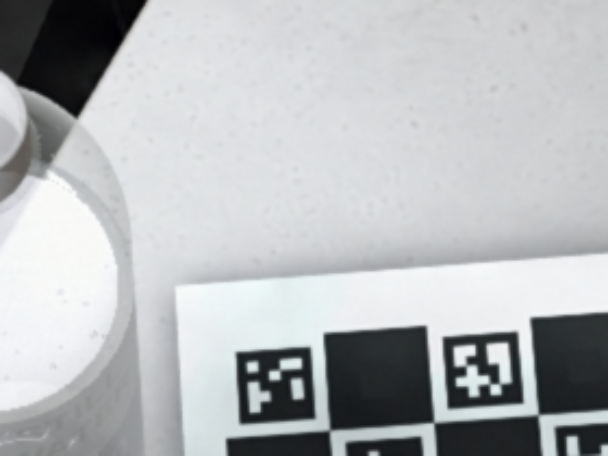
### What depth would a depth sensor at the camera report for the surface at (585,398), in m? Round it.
About 1.2 m

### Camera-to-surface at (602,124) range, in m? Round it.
About 1.3 m

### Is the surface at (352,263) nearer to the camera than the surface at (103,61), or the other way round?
The surface at (352,263)

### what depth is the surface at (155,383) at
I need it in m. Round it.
About 1.2 m

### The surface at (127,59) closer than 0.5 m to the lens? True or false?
False

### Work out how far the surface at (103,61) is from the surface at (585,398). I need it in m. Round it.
About 1.0 m

